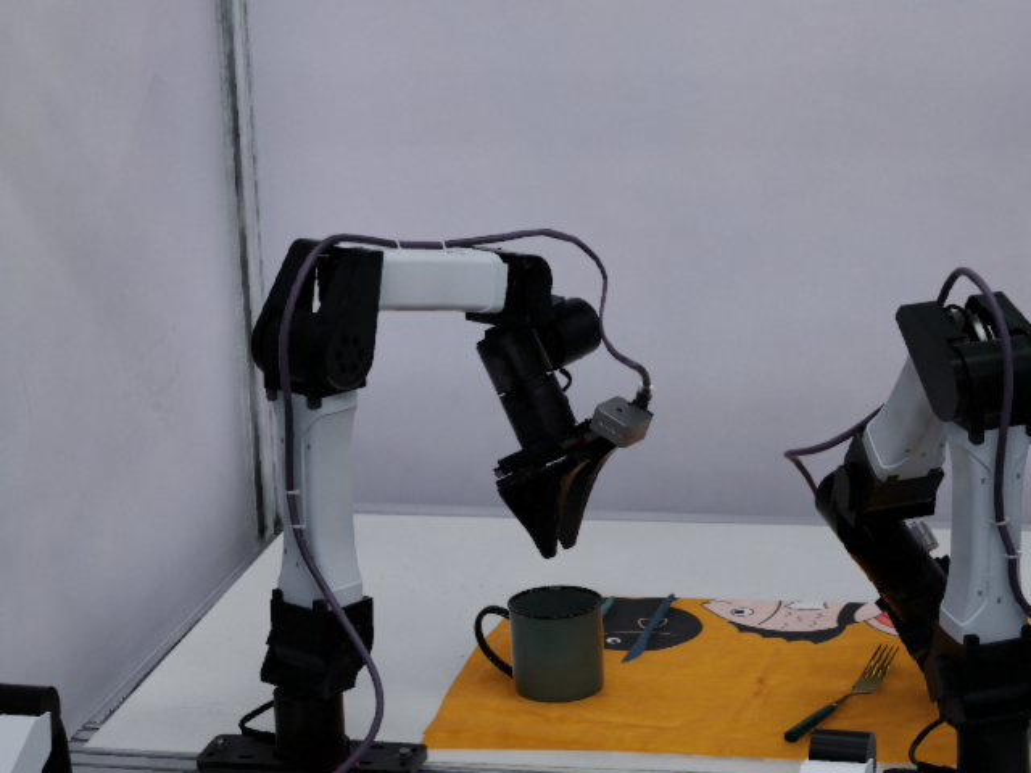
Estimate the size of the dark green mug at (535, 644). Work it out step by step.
Actual span: about 12.1 cm
Edges: (480, 647), (603, 642)
Span in the image = sqrt((603 - 480)^2 + (647 - 642)^2) = 123 px
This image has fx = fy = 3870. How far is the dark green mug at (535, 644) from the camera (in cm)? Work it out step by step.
Distance = focal length * actual span / span in the image = 3870 * 12.1 / 123 = 380.7 cm
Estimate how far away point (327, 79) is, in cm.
413.2
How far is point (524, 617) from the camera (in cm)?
359.9
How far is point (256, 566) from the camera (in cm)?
405.7
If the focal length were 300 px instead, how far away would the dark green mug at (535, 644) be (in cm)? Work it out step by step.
Distance = focal length * actual span / span in the image = 300 * 12.1 / 123 = 29.5 cm
